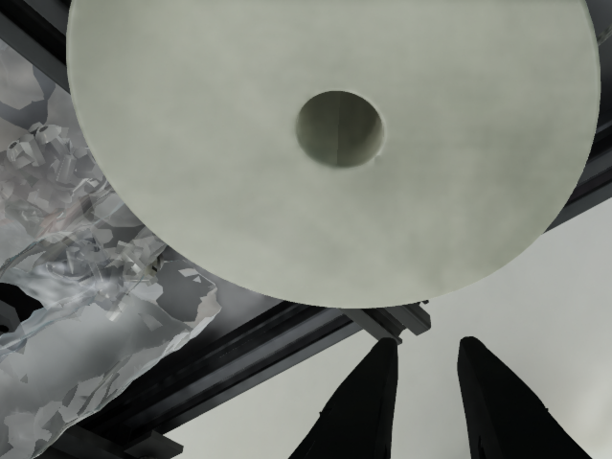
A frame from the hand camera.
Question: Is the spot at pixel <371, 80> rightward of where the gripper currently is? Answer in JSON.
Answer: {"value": false}

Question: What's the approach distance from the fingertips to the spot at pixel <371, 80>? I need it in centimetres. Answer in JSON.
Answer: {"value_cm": 0.8}

